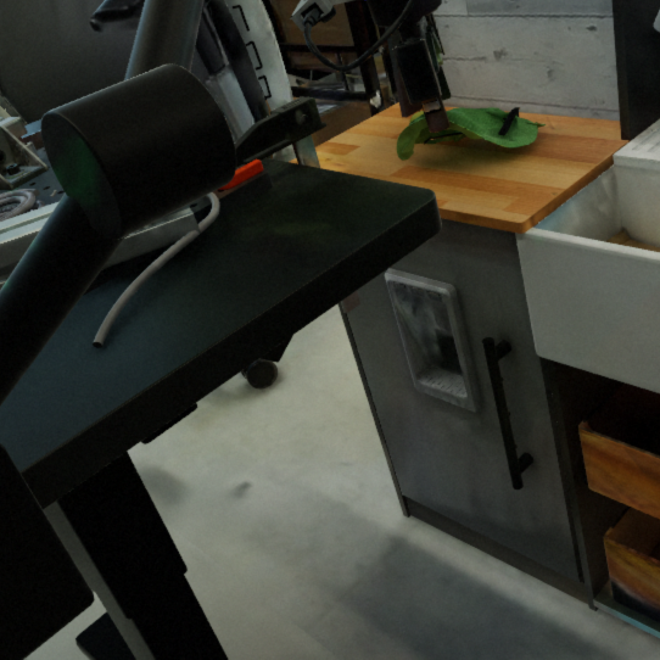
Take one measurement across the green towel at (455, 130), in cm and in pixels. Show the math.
Physical size ≈ 16.0 cm
Endpoints: (398, 137), (536, 121)
Size in the image = √((536 - 398)² + (137 - 121)²) = 139 px
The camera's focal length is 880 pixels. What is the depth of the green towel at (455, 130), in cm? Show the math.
Depth = focal length · physical size / size in the image = 880 · 16.0 / 139 = 101.3 cm
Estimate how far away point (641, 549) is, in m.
1.13
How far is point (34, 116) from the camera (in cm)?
217.1
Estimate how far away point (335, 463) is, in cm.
149.1
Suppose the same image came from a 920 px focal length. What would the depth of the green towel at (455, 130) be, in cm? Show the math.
Depth = focal length · physical size / size in the image = 920 · 16.0 / 139 = 105.9 cm
